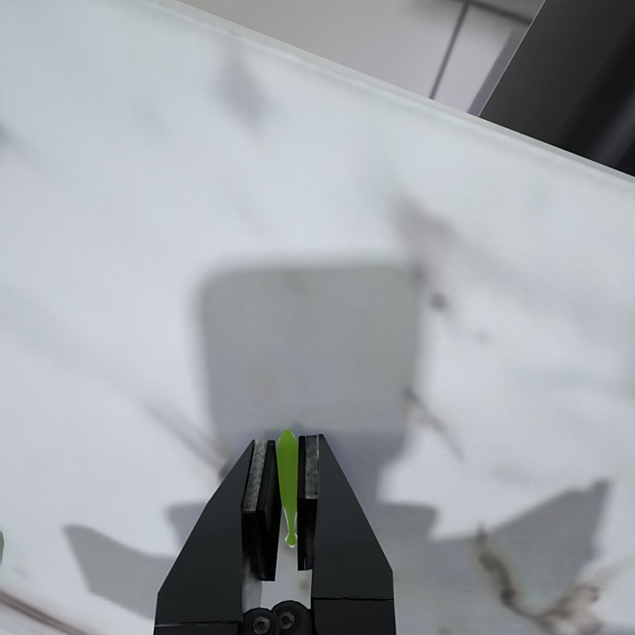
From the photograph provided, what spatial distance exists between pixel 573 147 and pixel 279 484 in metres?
0.242

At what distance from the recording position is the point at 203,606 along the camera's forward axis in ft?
0.287

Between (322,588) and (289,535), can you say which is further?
(289,535)

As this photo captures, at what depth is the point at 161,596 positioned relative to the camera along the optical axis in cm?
8.9

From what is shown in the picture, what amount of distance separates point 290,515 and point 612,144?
24.7cm

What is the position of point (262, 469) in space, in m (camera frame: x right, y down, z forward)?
(-0.013, 0.035, 0.118)

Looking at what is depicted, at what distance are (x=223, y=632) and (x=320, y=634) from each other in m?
0.016

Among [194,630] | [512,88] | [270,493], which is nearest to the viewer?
[194,630]

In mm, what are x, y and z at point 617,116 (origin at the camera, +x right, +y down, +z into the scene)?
(150, -101, 259)

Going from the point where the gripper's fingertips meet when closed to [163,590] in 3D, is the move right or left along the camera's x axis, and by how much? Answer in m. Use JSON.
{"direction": "left", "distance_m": 0.020}

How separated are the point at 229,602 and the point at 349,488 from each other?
34mm

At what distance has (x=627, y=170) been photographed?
27.0 cm

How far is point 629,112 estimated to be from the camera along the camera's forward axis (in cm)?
25.7

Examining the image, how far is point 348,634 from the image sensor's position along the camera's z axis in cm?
8.4

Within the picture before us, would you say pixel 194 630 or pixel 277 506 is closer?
pixel 194 630

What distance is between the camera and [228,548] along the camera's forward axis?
9.7 centimetres

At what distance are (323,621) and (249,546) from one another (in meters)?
0.034

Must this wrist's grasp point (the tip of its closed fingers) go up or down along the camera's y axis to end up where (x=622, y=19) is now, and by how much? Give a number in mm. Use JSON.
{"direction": "up", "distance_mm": 192}

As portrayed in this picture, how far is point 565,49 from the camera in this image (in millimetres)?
307

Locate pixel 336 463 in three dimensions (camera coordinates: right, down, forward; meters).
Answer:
(0.004, 0.034, 0.119)

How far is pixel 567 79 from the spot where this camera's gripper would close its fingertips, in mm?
280

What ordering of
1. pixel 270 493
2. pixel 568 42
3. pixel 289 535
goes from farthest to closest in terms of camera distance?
pixel 568 42
pixel 289 535
pixel 270 493

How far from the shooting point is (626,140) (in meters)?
0.263

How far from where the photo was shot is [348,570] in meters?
0.094

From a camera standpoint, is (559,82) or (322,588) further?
(559,82)

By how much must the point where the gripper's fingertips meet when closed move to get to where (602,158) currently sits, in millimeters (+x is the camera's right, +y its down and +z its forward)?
(155, -123, 134)
